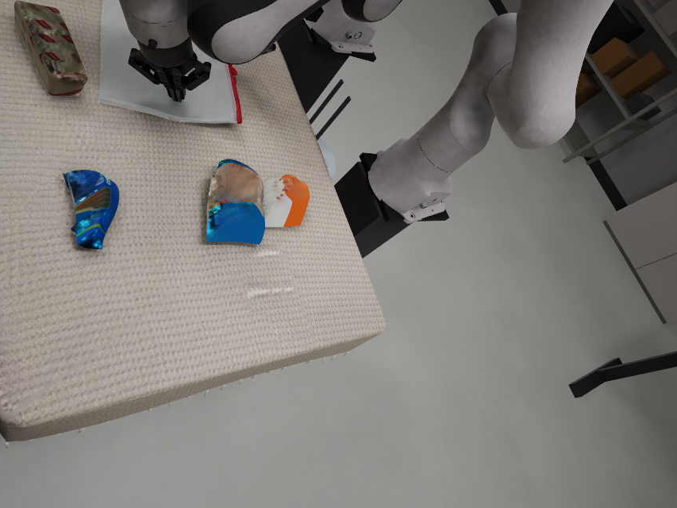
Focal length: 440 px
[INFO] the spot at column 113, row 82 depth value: 69.8 centimetres
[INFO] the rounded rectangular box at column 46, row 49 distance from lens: 60.7 centimetres
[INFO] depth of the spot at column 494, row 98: 74.2 centimetres
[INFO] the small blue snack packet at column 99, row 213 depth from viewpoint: 55.8 centimetres
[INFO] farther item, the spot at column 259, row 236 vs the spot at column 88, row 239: the spot at column 259, row 236
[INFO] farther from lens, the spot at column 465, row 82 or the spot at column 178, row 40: the spot at column 465, row 82
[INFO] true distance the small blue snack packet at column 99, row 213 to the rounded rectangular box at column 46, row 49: 26.8 centimetres
